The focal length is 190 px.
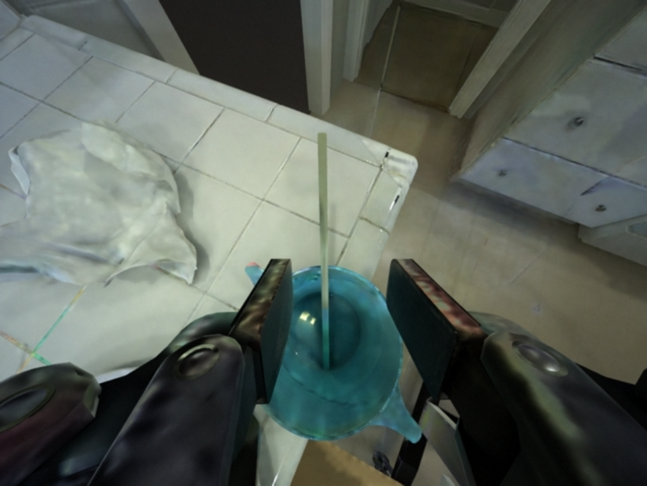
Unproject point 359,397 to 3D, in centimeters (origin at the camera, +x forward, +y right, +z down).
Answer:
(12.7, 2.3, 10.1)

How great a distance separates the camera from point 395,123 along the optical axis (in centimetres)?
140.7

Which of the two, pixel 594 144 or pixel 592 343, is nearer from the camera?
pixel 594 144

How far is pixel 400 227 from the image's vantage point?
1.196 meters

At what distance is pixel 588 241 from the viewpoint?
109.9 cm

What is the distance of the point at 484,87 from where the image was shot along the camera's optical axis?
120.9cm

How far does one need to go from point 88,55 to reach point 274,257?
409 millimetres

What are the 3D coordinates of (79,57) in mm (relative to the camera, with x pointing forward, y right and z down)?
(277, -347, -264)

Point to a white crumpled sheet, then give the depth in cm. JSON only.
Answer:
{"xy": [80, 203], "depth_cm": 17.2}

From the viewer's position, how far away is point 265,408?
0.112m

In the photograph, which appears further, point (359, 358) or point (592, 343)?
point (592, 343)

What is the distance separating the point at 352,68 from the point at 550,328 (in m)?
2.045

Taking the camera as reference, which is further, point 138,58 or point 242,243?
point 138,58

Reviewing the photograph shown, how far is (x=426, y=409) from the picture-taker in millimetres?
777

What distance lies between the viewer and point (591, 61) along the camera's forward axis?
23.27 inches

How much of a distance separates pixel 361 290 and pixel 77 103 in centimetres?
42.6

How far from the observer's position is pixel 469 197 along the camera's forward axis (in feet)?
4.102

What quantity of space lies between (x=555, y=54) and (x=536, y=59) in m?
0.163

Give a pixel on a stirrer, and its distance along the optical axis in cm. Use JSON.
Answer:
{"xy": [324, 216], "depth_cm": 11.7}
